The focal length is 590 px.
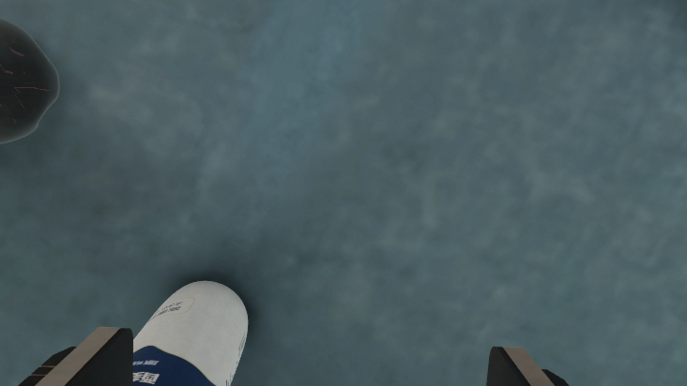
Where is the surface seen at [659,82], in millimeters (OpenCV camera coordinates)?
(176, -62, 331)

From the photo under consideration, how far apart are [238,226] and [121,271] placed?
71mm

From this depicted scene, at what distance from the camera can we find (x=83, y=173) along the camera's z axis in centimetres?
32.4

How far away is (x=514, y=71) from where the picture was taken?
0.327m

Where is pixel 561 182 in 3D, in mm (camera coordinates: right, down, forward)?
(124, -6, 336)

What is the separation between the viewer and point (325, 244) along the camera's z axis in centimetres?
33.5

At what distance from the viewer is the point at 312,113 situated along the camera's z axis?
325 millimetres

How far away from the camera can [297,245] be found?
1.096 feet

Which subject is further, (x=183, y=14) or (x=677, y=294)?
(x=677, y=294)

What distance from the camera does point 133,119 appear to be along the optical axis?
12.66 inches

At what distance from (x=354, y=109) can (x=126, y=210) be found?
139 millimetres

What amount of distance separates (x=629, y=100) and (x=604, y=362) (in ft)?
0.503

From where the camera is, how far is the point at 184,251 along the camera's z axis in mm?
332

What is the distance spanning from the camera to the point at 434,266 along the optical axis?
339 millimetres

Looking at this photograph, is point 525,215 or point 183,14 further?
point 525,215

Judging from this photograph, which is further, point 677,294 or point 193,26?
point 677,294

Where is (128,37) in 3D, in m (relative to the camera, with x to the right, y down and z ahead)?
(-0.116, -0.083, 0.316)

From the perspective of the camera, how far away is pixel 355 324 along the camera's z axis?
1.119ft

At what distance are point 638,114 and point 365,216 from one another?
0.537 feet

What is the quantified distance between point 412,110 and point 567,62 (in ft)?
0.294

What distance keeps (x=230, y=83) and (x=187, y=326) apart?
134 millimetres
